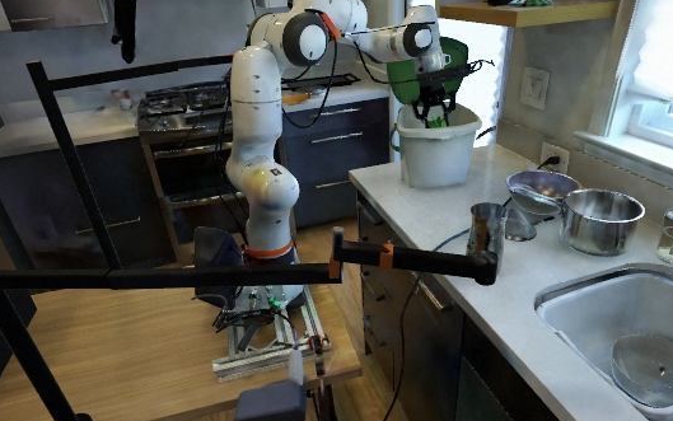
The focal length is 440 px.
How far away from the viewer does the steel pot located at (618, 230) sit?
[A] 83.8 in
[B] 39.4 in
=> B
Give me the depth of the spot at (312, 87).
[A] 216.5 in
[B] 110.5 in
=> B
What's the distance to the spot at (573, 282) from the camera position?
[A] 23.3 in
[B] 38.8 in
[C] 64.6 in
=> B
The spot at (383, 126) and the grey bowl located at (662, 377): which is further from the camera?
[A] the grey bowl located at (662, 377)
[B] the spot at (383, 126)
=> B
